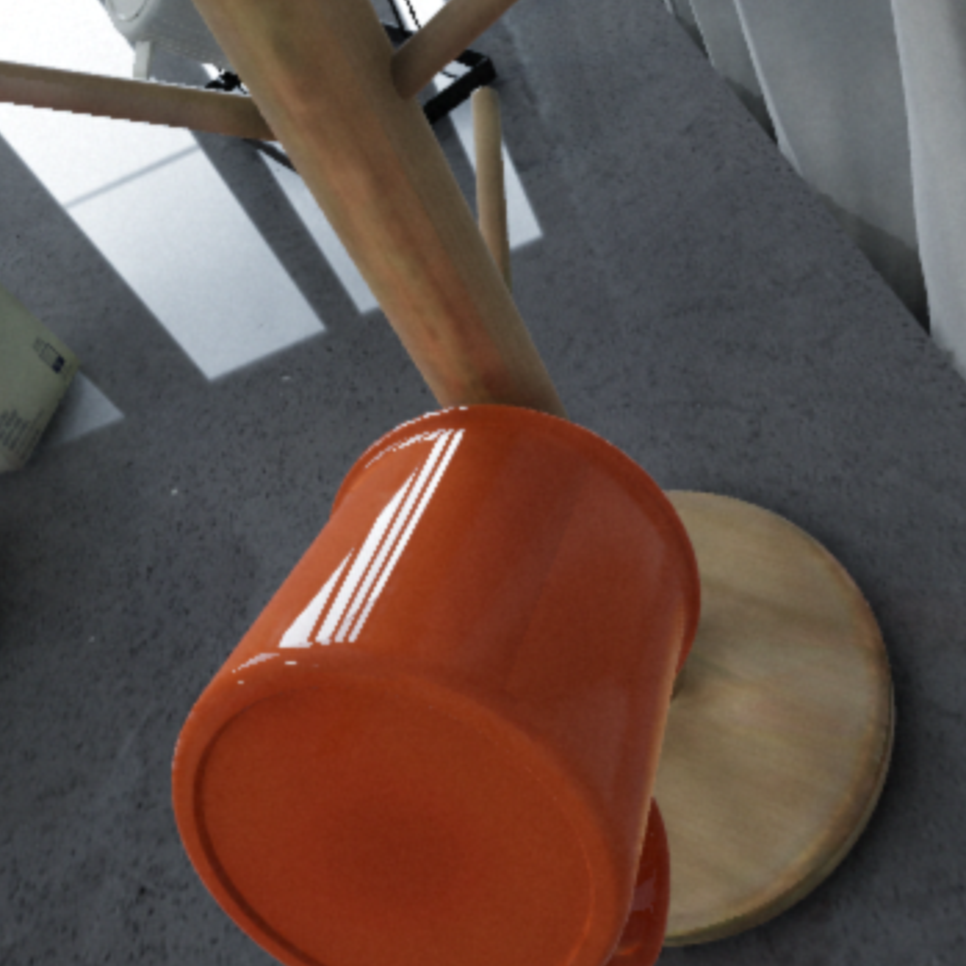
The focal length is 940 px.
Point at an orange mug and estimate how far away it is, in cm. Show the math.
Location: (447, 781)
Endpoints: (207, 687), (664, 734)
Size in the image = sqrt((664 - 207)^2 + (734 - 687)^2) = 459 px
Actual size ≈ 6.3 cm
Distance from the camera = focal length * actual size / size in the image = 940 * 6.3 / 459 = 12.9 cm
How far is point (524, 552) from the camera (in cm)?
13.5
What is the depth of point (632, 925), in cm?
16.1
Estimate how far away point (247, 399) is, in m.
0.44
